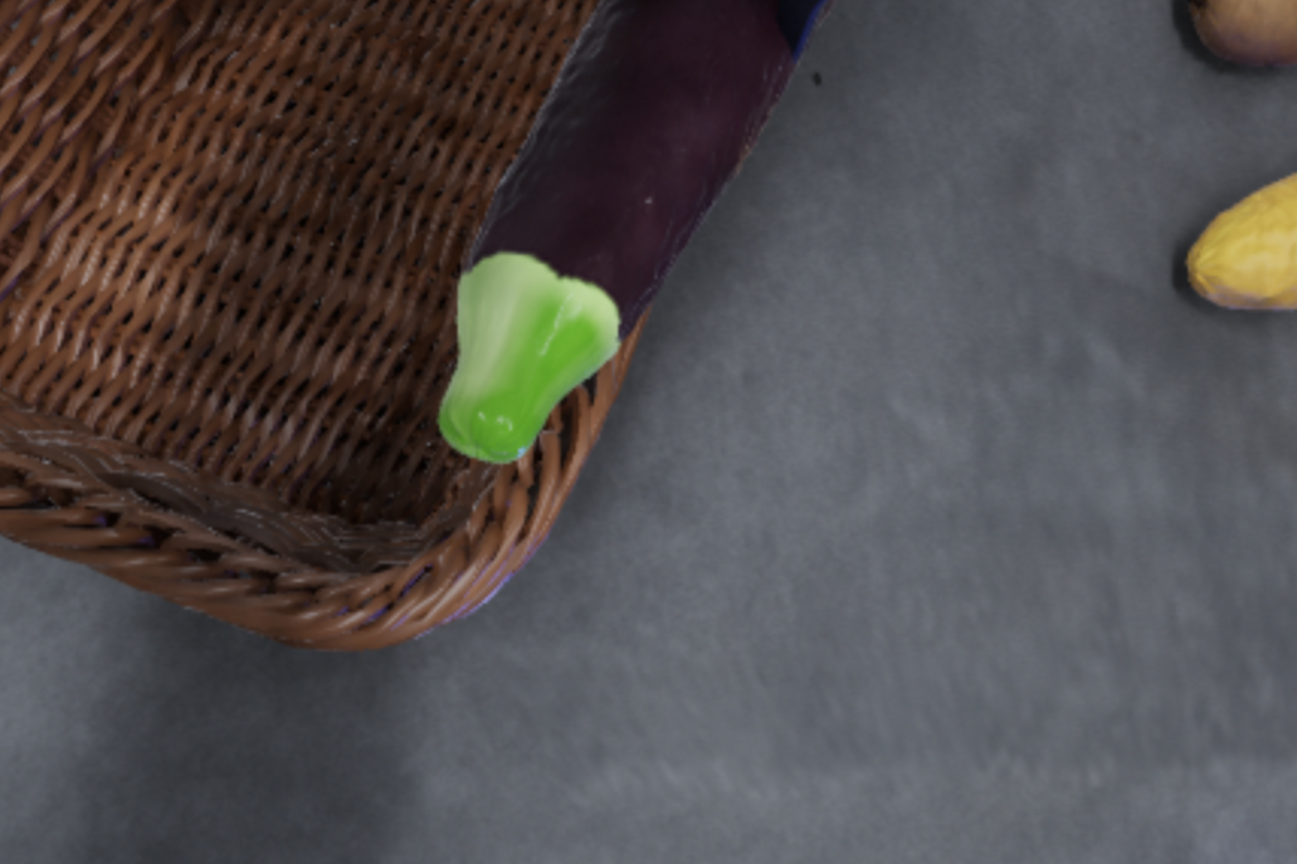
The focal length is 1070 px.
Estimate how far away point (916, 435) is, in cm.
29.1
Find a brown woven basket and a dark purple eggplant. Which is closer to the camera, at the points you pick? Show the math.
Brown woven basket: at (192, 46), depth ≈ 30.3 cm
Dark purple eggplant: at (704, 80), depth ≈ 17.2 cm
Depths: 17.2 < 30.3
Closer to the camera: dark purple eggplant
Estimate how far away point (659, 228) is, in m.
0.166
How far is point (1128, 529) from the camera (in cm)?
28.7
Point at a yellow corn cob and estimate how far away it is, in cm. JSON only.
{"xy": [1265, 265], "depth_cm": 28.8}
